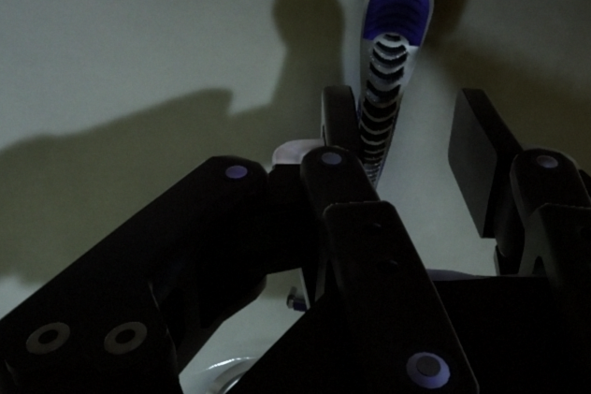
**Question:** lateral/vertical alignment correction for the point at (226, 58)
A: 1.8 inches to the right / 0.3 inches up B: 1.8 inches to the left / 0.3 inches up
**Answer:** B

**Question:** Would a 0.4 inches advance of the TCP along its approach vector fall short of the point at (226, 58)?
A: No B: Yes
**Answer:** B

